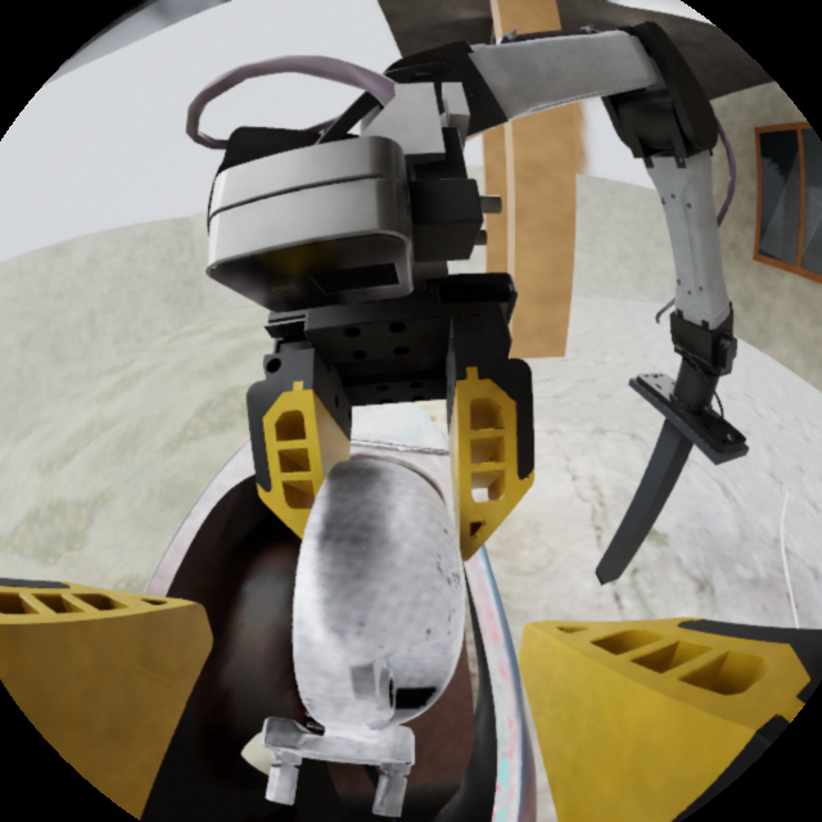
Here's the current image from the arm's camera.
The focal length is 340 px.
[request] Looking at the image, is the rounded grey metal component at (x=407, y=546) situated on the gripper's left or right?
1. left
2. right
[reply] 2. right
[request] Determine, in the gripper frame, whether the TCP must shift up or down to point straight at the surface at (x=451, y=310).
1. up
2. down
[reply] 1. up
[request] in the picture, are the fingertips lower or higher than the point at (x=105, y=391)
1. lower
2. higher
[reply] 1. lower
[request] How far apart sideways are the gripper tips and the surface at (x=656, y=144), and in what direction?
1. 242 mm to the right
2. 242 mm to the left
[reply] 1. 242 mm to the right
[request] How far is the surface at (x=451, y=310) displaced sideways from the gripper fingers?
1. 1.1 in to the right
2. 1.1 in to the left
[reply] 1. 1.1 in to the right
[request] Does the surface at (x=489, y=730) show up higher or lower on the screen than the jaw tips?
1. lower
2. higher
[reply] 1. lower
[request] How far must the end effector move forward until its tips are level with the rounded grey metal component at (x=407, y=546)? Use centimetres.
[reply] 1.3 cm
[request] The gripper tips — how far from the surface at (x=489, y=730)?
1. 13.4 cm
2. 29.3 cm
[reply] 2. 29.3 cm
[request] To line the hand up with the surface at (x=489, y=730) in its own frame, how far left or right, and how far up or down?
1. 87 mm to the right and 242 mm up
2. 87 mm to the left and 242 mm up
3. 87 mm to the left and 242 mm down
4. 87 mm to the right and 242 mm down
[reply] 4. 87 mm to the right and 242 mm down
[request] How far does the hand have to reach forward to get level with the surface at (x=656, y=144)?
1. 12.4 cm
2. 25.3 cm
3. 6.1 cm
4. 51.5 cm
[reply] 1. 12.4 cm
